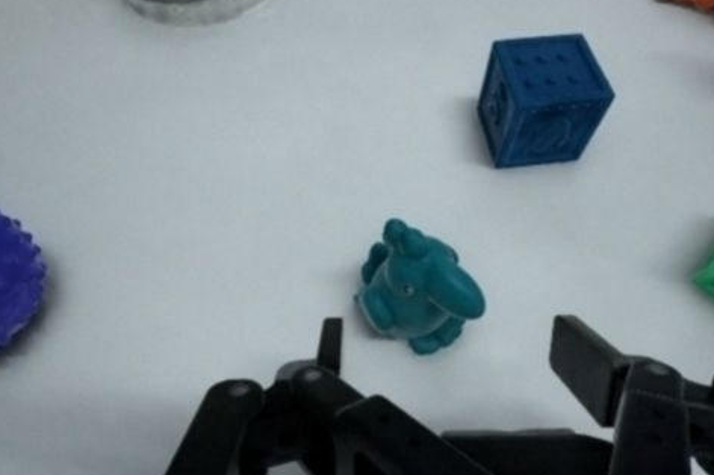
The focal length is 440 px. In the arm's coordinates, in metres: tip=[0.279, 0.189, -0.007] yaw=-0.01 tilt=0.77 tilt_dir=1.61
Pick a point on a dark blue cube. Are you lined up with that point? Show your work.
Dark blue cube: at (568, 100)
Spot straight below the gripper: (425, 366)
Offset right in the image ≈ 0.083 m
Offset up in the image ≈ 0.129 m
Image right, in the arm's axes = (cos(yaw), sin(yaw)) = (cos(-0.01), sin(-0.01)) = (1.000, -0.010)
Image up, in the arm's axes = (-sin(yaw), cos(yaw)) = (0.010, 1.000)
Move = offset right × image right + offset up × image up = 0.083 × (1.000, -0.010) + 0.129 × (0.010, 1.000) = (0.084, 0.128) m
Goal = tip + move = (0.279, 0.189) + (0.084, 0.128) = (0.363, 0.317) m
Length of the move = √(0.084² + 0.128²) = 0.153 m
Lined up (within 0.02 m)? 0.153 ≥ 0.02, so no
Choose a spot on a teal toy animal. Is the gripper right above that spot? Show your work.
Teal toy animal: at (439, 300)
Spot straight below the gripper: (425, 366)
Offset right in the image ≈ 0.002 m
Offset up in the image ≈ 0.013 m
Image right, in the arm's axes = (cos(yaw), sin(yaw)) = (cos(-0.01), sin(-0.01)) = (1.000, -0.010)
Image up, in the arm's axes = (-sin(yaw), cos(yaw)) = (0.010, 1.000)
Move = offset right × image right + offset up × image up = 0.002 × (1.000, -0.010) + 0.013 × (0.010, 1.000) = (0.002, 0.013) m
Goal = tip + move = (0.279, 0.189) + (0.002, 0.013) = (0.281, 0.202) m
Length of the move = √(0.002² + 0.013²) = 0.013 m
Lined up (within 0.02 m)? 0.013 < 0.02, so yes
